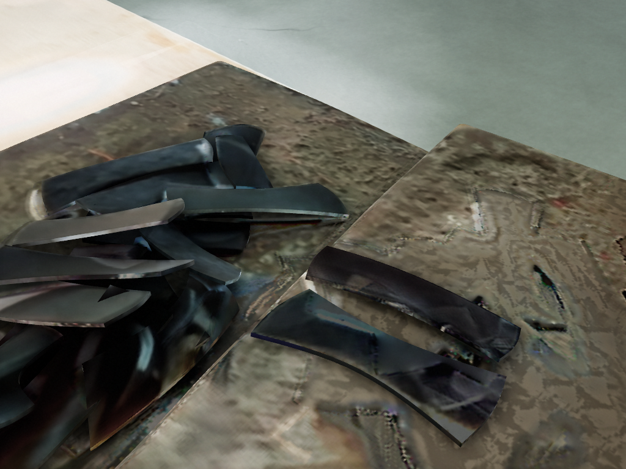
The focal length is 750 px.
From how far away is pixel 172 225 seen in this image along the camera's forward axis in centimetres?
24.0

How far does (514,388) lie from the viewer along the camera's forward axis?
0.18 m

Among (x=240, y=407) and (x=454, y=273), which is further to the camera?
(x=454, y=273)

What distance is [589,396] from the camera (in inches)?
7.14

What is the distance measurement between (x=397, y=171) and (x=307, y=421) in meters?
0.14

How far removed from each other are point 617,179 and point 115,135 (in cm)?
18.4

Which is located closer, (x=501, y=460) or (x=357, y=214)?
(x=501, y=460)

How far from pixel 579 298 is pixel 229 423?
10.4cm

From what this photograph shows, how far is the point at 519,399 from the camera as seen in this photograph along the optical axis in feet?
0.59

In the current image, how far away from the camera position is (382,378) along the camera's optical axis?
0.588 ft

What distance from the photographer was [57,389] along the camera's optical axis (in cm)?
17.6

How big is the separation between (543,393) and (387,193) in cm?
8.6

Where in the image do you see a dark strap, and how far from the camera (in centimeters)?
(389,360), 18.4 centimeters

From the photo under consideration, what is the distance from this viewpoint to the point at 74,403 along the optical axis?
0.17 m

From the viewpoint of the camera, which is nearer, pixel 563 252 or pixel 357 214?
pixel 563 252

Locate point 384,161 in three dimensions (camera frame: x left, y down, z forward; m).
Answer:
(-0.027, -0.028, 0.288)

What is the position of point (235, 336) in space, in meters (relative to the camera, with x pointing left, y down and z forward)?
(0.022, 0.029, 0.212)

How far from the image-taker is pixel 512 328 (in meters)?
0.20
